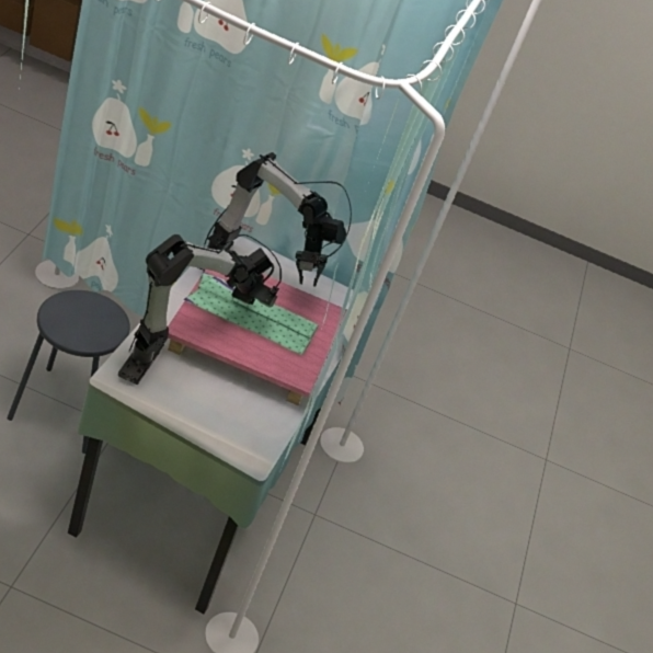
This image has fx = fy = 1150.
The range from the camera to the spot at pixel (471, 508) is 15 ft.
Between the spot at pixel (530, 608) and the spot at pixel (604, 526), the distance is 2 ft.
Checking the spot at pixel (259, 354) against the spot at pixel (460, 454), the one with less depth is the spot at pixel (259, 354).
